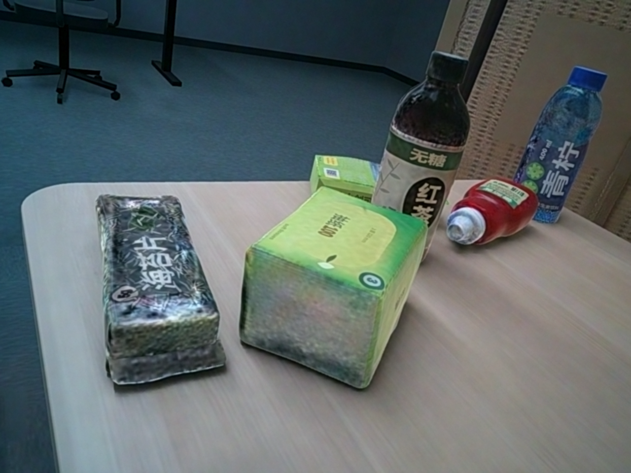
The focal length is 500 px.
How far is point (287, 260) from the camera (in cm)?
29.3
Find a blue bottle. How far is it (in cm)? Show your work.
Location: (563, 119)
Opposite edges: (528, 140), (582, 162)
Size in pixels = sqrt((582 - 528)^2 + (162 - 140)^2) = 58 px
Real size ≈ 7.3 cm
Depth = focal length * real size / size in pixels = 500 * 7.3 / 58 = 62.9 cm
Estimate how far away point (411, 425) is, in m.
0.301
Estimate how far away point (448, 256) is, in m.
0.514
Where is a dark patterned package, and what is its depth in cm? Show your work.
Location: (141, 337)
Opposite edges: (102, 289), (208, 283)
Size in pixels = sqrt((208 - 102)^2 + (289 - 283)^2) = 106 px
Real size ≈ 6.2 cm
Depth = focal length * real size / size in pixels = 500 * 6.2 / 106 = 29.2 cm
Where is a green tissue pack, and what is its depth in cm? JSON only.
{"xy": [351, 307], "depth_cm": 28.8}
